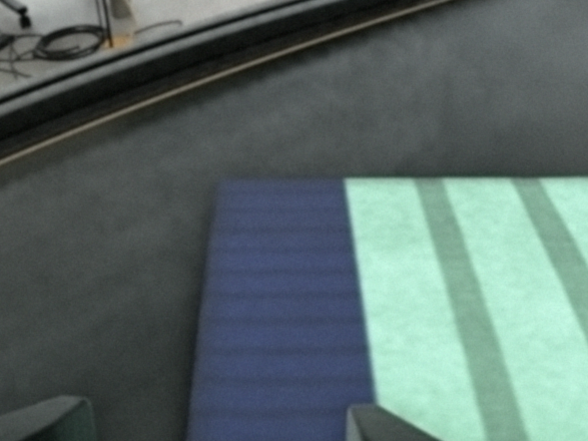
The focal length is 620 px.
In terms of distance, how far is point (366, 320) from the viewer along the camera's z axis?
0.119m

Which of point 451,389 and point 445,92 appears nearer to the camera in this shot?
point 451,389

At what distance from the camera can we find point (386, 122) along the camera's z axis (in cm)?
19.6

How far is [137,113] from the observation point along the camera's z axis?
0.655 ft

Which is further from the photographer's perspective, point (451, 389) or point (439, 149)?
point (439, 149)

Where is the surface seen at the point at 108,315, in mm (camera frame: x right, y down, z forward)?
(-41, 21, 131)

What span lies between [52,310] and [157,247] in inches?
1.21

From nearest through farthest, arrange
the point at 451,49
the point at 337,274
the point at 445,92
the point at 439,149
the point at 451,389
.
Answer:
1. the point at 451,389
2. the point at 337,274
3. the point at 439,149
4. the point at 445,92
5. the point at 451,49

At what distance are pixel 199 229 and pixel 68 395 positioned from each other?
56 millimetres

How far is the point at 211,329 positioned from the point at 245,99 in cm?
11.0

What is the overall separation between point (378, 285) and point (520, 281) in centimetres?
3.2

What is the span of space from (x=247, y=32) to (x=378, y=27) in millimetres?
67

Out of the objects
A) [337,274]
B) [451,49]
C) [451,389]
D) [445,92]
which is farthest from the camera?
[451,49]

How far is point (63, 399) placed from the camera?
7.6cm

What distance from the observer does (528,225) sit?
14.2 centimetres

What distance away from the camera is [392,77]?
22.1 cm

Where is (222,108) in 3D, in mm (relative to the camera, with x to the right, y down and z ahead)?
(-24, -37, 202)

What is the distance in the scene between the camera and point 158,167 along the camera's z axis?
175mm

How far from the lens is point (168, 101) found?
20.6 cm

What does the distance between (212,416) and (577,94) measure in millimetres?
186

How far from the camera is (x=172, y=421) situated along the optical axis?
0.111m

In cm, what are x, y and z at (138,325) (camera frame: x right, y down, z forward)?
(-3.4, 2.3, 12.9)

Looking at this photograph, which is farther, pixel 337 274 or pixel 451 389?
pixel 337 274
